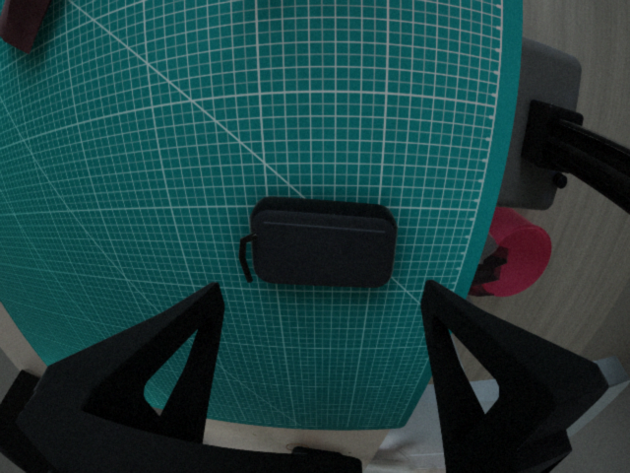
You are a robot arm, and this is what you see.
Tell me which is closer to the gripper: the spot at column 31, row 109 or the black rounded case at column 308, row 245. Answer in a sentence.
Between the spot at column 31, row 109 and the black rounded case at column 308, row 245, my fingertips are closest to the black rounded case at column 308, row 245.
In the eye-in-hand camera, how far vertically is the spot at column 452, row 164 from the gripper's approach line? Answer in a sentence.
Relative to where the jaws point in the wrist view, the spot at column 452, row 164 is 4.5 cm up.
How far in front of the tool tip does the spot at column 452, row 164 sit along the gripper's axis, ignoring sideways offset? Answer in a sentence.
In the gripper's forward direction, the gap from the tips to the spot at column 452, row 164 measures 3.3 cm.
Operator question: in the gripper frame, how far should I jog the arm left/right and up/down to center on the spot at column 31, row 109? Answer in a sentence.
The gripper should go 16.6 cm to the left and 8.7 cm up.
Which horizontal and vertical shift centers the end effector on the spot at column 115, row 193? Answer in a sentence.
Getting the TCP in line with the spot at column 115, row 193 takes 10.9 cm to the left and 3.0 cm up.
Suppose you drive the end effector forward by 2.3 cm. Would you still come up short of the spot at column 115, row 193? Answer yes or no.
yes
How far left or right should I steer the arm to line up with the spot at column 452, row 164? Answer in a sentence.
The sideways correction needed to align the end effector with the spot at column 452, row 164 is 5.7 cm to the right.
